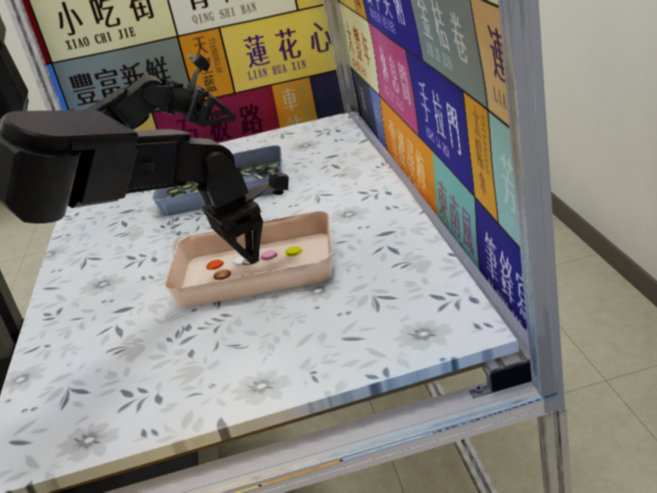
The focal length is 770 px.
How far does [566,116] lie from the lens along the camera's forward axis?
2516 millimetres

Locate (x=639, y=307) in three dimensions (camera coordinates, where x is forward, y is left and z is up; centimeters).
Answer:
(222.1, -91.4, -18.0)

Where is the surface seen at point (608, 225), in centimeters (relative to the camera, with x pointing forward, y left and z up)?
(241.1, -89.2, 6.7)

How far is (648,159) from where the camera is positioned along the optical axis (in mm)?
2063

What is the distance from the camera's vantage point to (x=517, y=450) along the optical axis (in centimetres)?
182.8

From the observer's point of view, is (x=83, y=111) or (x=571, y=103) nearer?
(x=83, y=111)

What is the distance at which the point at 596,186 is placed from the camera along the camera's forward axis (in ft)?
7.95

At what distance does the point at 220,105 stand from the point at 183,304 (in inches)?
23.29

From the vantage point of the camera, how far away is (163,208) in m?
1.56

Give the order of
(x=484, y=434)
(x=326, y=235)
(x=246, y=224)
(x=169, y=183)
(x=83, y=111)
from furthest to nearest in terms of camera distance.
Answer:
1. (x=484, y=434)
2. (x=326, y=235)
3. (x=246, y=224)
4. (x=169, y=183)
5. (x=83, y=111)

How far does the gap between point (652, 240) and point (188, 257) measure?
4.624 ft

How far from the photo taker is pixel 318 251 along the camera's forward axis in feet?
4.28

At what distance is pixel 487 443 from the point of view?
1.87 metres

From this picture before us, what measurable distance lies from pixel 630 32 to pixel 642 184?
424 mm

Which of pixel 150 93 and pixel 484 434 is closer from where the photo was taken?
pixel 150 93

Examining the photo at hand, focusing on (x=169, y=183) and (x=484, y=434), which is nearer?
(x=169, y=183)

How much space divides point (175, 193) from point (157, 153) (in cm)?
57.7

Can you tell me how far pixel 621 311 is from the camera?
222.1 cm

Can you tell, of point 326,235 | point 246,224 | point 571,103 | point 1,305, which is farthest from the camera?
point 571,103

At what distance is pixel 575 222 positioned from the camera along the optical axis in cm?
263.9

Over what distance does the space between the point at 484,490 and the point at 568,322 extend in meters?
0.84

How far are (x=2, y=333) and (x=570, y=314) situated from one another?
1541 millimetres

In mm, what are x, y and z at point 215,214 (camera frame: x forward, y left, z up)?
(1211, 176, 50)
